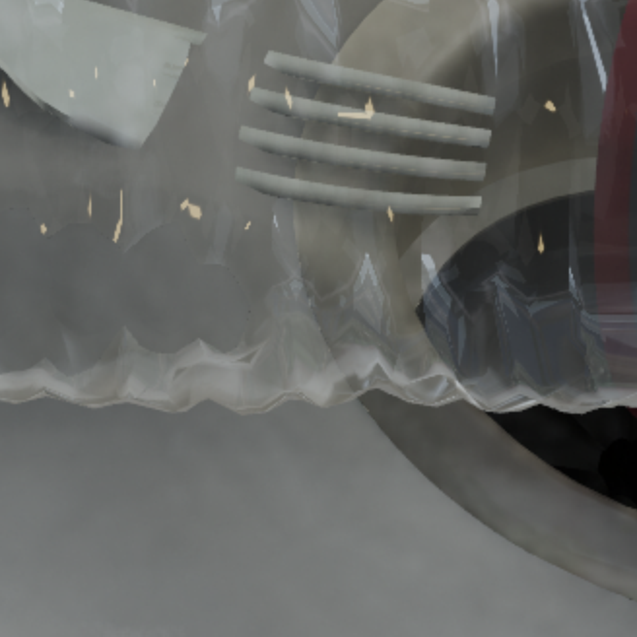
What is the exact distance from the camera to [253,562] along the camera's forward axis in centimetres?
25.5

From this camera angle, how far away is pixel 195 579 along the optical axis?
253 millimetres

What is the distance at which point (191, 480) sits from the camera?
26.0 centimetres

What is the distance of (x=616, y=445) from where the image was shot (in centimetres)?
36.2

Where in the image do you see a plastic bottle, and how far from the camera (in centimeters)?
[564,232], 23.0 centimeters

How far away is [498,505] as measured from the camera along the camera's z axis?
0.268 meters
